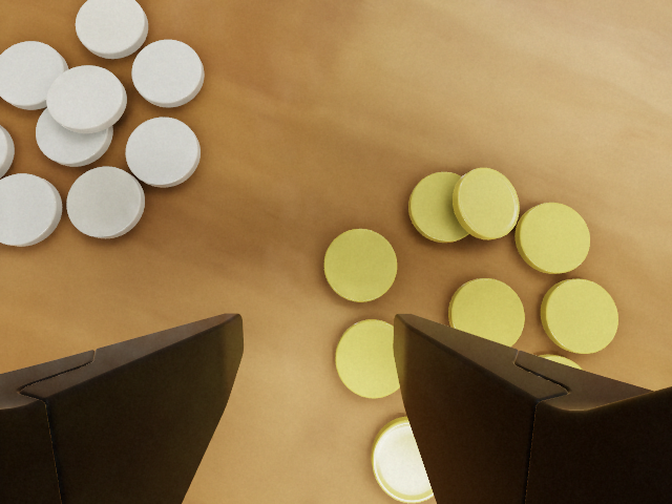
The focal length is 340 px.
Distance and direction, both horizontal and vertical, from the gripper's aim to the white coin at pixel (59, 149)?
Left: 4.1 inches, up: 2.1 inches
how far left or right do the fingers have to go to be in line with the yellow disc at pixel (573, 316)
Right: 3.8 inches
which direction should the robot hand go, and how much, to face point (349, 447) straight on
Right: 0.4 inches, down: 2.3 inches
how far is point (431, 492) away from the gripper tips
About 3.3 inches
How far apart sideways are the gripper tips and point (462, 108), and in what direction?
Right: 2.3 inches
